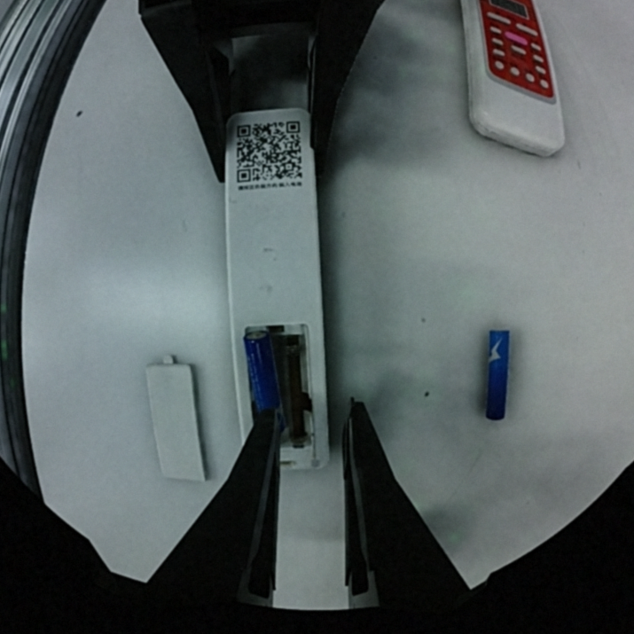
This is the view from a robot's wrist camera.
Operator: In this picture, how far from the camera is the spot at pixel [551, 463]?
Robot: 15.4 cm
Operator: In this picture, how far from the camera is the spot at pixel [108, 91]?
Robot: 14.1 cm
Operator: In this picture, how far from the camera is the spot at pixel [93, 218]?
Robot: 14.6 cm
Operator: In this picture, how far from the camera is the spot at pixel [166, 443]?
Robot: 14.9 cm
